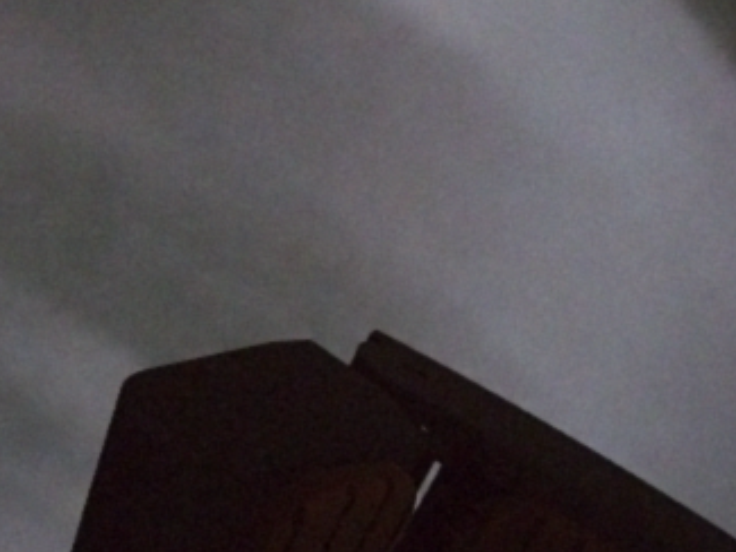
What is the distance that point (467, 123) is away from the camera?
17.6 centimetres

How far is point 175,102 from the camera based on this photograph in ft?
0.52

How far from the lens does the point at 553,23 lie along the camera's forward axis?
0.18 meters

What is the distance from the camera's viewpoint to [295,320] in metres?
0.17

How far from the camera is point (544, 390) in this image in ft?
0.64

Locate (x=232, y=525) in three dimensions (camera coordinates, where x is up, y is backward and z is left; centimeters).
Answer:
(-1.5, -4.0, 0.8)

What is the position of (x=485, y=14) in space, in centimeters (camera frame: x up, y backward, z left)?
(6.4, -17.2, -3.1)

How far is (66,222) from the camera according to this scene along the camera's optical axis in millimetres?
157

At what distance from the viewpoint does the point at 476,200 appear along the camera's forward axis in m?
0.18

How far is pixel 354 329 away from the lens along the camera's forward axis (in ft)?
0.59

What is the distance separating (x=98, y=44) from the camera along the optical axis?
0.15 metres

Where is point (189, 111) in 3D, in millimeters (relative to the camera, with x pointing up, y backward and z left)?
(38, -159, 39)
